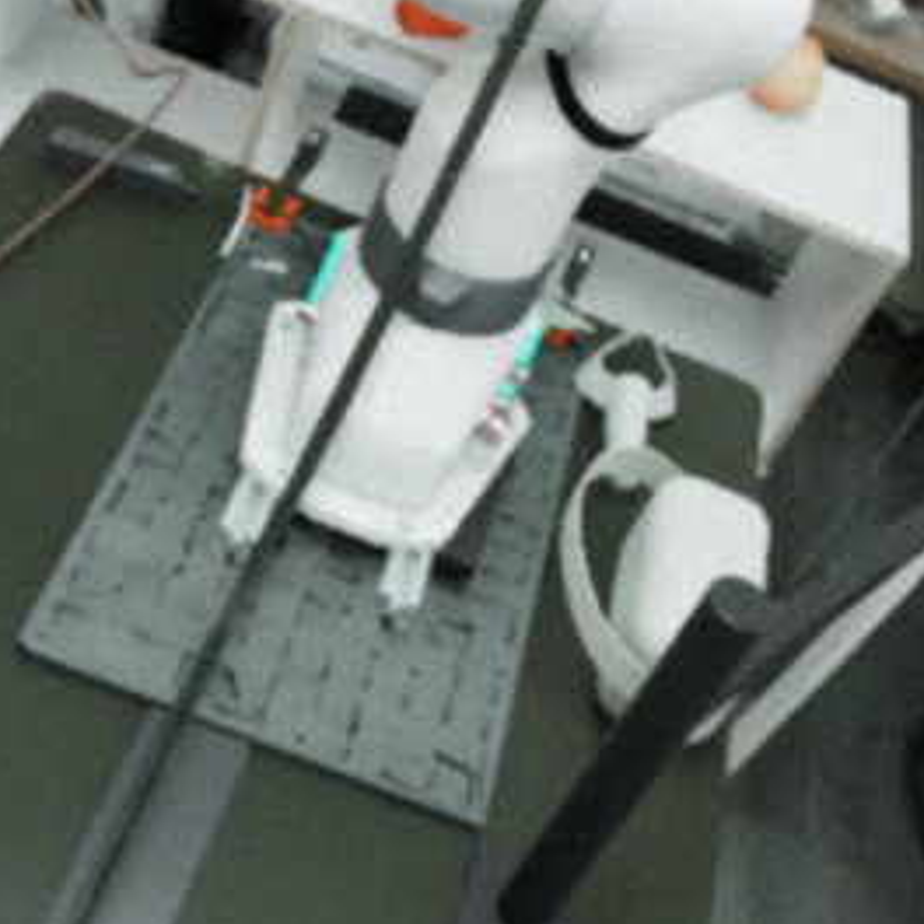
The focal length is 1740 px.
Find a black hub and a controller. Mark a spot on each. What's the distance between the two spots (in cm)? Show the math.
Black hub: at (134, 173), depth ≈ 124.7 cm
Controller: at (635, 407), depth ≈ 124.9 cm
Offset across the image ≈ 39.6 cm
Depth offset = 124.9 - 124.7 = 0.2 cm
Distance = √(offset across the image² + depth offset²) = √(39.6² + 0.2²) = 39.6 cm
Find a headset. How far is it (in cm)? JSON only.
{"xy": [698, 516], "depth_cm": 108.9}
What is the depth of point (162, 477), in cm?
106.7
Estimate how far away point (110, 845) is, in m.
0.879
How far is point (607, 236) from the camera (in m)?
2.008
